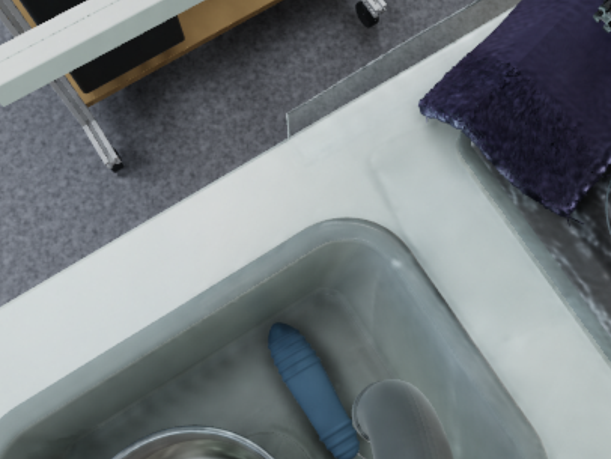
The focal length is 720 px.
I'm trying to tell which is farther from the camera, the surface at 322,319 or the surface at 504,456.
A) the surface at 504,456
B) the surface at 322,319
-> B)
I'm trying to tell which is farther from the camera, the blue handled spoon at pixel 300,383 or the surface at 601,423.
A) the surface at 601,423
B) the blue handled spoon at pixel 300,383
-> B)
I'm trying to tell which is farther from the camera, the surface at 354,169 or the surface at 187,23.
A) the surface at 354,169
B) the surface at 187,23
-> B)
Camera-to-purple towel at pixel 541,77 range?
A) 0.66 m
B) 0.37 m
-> B)
